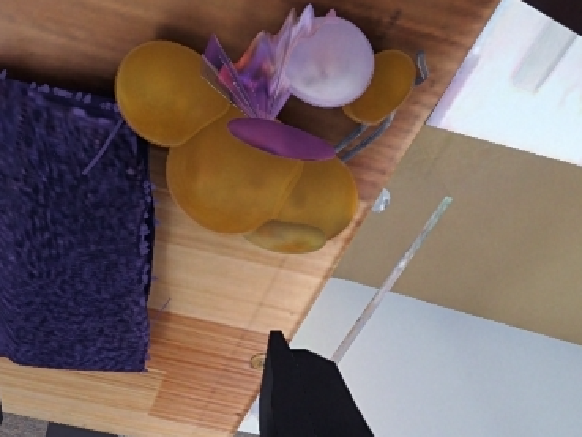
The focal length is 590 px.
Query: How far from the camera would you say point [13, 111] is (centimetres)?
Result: Approx. 12.7 cm
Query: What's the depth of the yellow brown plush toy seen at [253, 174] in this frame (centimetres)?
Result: Approx. 12.7 cm
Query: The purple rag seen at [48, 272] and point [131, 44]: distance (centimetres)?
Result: Approx. 6.7 cm
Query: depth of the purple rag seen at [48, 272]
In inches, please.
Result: Approx. 6.1 in
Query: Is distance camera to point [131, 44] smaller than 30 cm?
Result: Yes
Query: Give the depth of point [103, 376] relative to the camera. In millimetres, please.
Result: Approx. 207 mm
